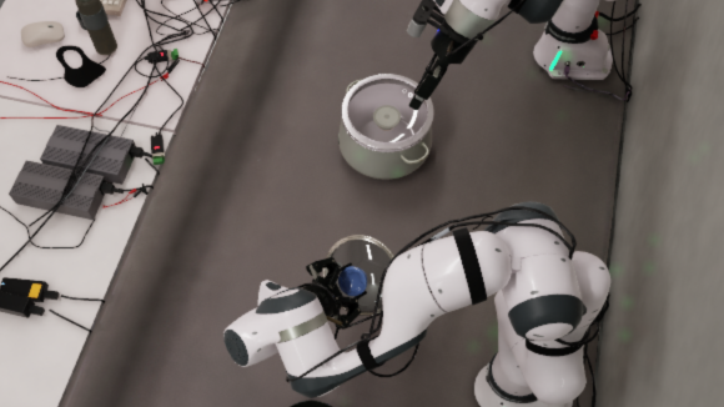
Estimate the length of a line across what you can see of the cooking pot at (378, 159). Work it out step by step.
Actual span ≈ 24.6 cm
Edges: (339, 147), (429, 153)
Span in pixels = √((429 − 339)² + (153 − 147)²) = 90 px
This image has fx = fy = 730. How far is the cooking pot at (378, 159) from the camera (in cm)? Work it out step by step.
Depth = focal length × actual span ÷ span in pixels = 730 × 24.6 ÷ 90 = 199.5 cm
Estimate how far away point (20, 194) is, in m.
1.934
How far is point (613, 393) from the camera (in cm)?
159.9
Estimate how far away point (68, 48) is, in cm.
221.7
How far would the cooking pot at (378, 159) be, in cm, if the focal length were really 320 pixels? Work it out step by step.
Depth = focal length × actual span ÷ span in pixels = 320 × 24.6 ÷ 90 = 87.5 cm
